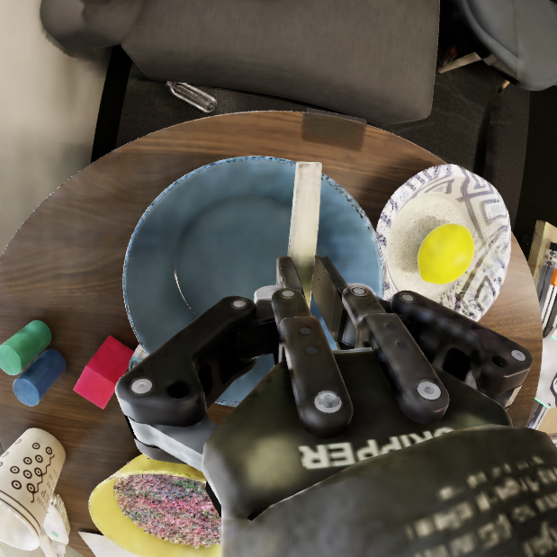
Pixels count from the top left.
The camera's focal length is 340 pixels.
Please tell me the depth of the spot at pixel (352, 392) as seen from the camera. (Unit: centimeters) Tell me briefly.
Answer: Close to 8.1 cm.
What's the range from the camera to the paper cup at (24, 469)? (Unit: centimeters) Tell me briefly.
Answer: The depth is 22.8 cm.
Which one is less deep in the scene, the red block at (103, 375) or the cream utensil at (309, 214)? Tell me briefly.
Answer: The cream utensil.
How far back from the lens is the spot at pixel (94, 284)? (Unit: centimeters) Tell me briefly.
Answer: Roughly 26.6 cm.
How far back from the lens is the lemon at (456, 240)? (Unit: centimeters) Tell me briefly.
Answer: The camera is 25.1 cm from the lemon at (456, 240).
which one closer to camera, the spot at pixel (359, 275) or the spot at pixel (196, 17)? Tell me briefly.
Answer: Closer: the spot at pixel (359, 275)
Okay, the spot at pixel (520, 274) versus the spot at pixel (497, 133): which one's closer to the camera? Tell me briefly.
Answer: The closer one is the spot at pixel (520, 274).
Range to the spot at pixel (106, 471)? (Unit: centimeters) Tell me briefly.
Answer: Close to 31.7 cm.
